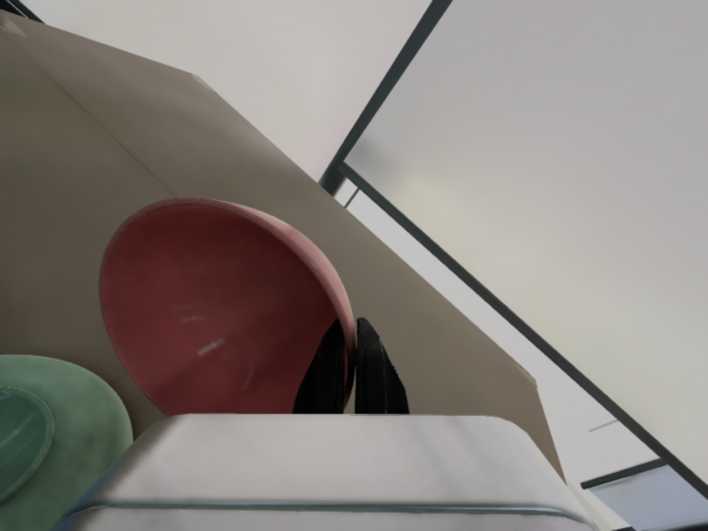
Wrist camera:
<question>From the camera's point of view, how much farther is the spot at pixel 108,414 than the spot at pixel 312,500? A rough figure will do.</question>
<answer>Around 14cm deeper.</answer>
<question>What's the z-distance of the spot at pixel 52,124 from the camera? A rough figure will do.</question>
<answer>Depth: 34cm.</answer>
<question>Of the spot at pixel 461,344 and the spot at pixel 180,283, which has the smaller depth?</question>
<answer>The spot at pixel 180,283 is closer to the camera.</answer>
<question>Can you tell me whether the spot at pixel 483,400 or the spot at pixel 133,261 is closer to the camera?</question>
<answer>The spot at pixel 133,261 is nearer.</answer>
